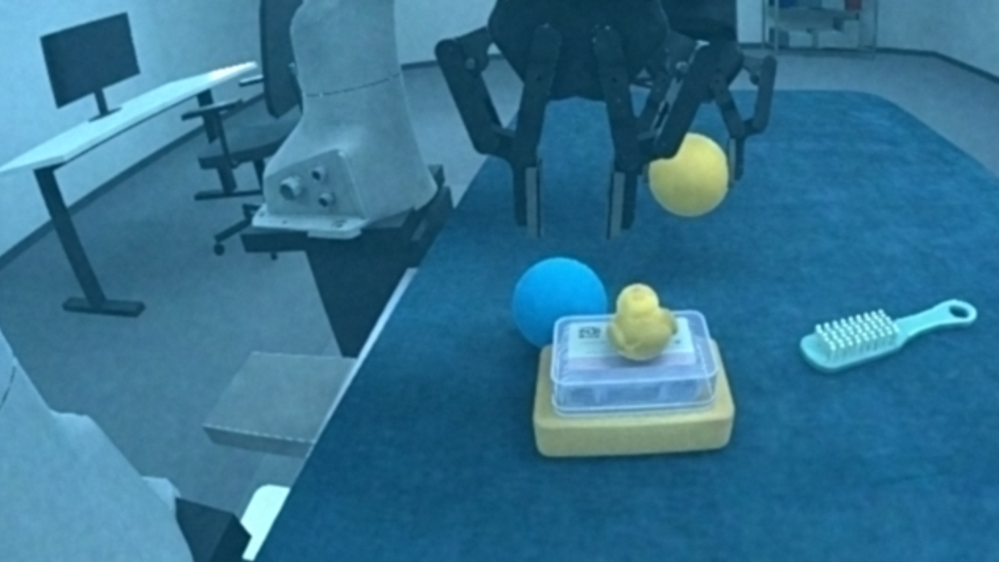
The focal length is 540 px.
From the lens, the yellow duck seen at 646,321 is about 11 inches away.
Seen from the camera, the yellow ball seen at 679,191 lies at a depth of 15 inches.
